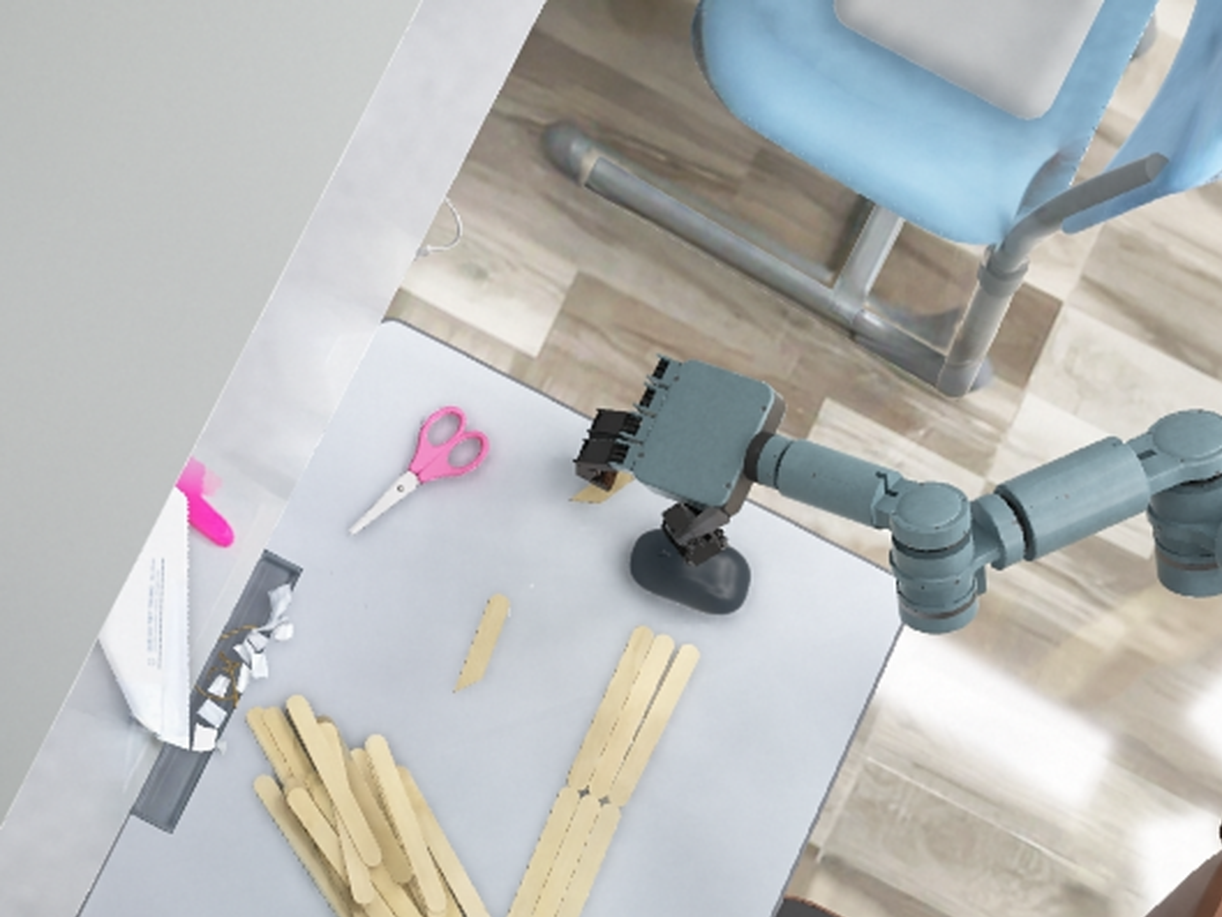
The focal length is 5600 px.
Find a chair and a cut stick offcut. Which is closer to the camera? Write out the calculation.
Chair: at (751, 63), depth ≈ 502.6 cm
Cut stick offcut: at (470, 673), depth ≈ 446.7 cm
Compare the depths: 446.7 < 502.6
Answer: cut stick offcut
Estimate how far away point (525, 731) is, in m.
4.47
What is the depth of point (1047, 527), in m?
4.33
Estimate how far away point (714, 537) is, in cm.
440.3
